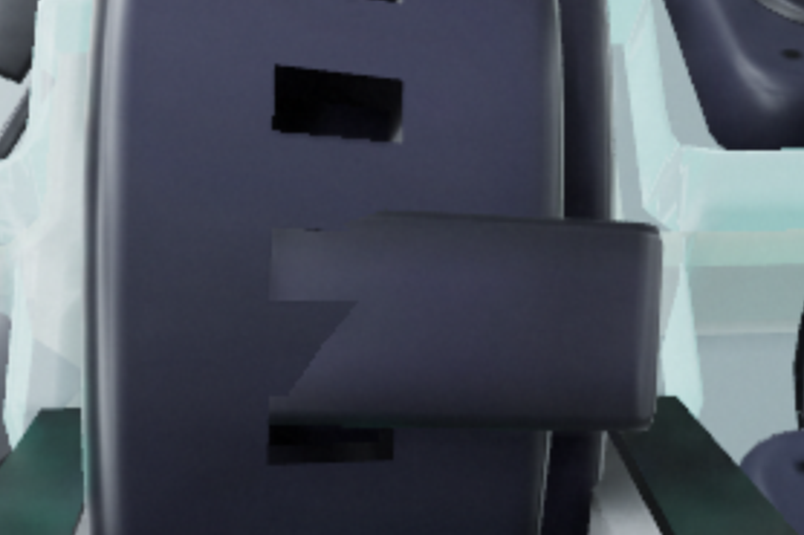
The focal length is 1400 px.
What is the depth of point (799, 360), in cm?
14.4
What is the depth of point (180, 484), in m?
0.056
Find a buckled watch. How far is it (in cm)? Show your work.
Pixel: (464, 354)
Opposite edges: (81, 386), (655, 386)
Size in the image = 655 - 81 = 574 px
Actual size ≈ 2.3 cm
Distance = focal length * actual size / size in the image = 1400 * 2.3 / 574 = 5.6 cm
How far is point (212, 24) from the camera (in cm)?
5.6
